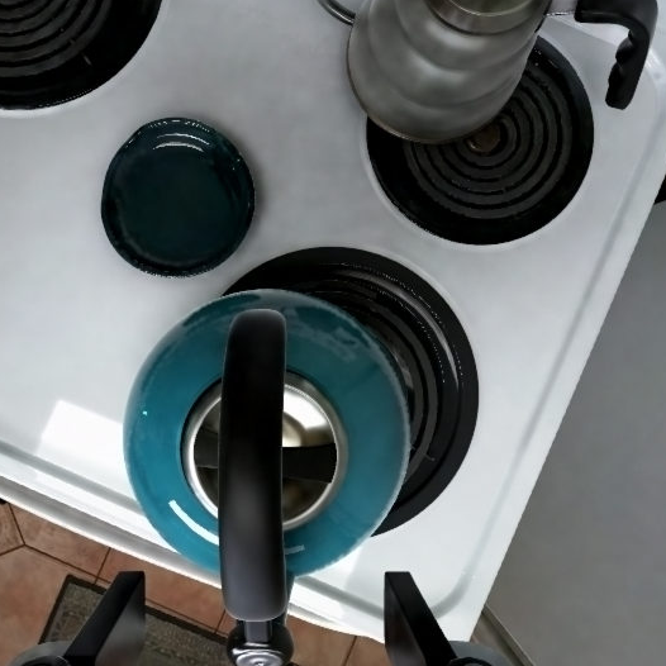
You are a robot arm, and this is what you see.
Q: left or right for the silver stove top kettle at 426,65
A: Right.
Q: How far the fingers are from the teal stove top kettle at 245,362?
A: 9.6 cm.
Q: What lateral offset separates the dark small dish at 153,226 from the gripper's fingertips?
A: Left 10.0 cm.
Q: What is the spot at 77,147's position relative to the fingertips, in the tool frame?
A: Left 16.6 cm, up 23.2 cm, forward 25.5 cm.
Q: Is the spot at 89,419 leftwards compared to the claw? Answer yes or no.
A: Yes.
Q: Suppose you drive the end effector forward by 33 cm. Would you still come up short of the spot at 89,419? Answer yes or no.
A: No.
Q: Based on the hand-eye camera, up or down to aim at the silver stove top kettle at 426,65?
A: Up.
Q: How deep is the silver stove top kettle at 426,65 relative to the fingertips, in the gripper's pointing direction?
A: 17.3 cm.
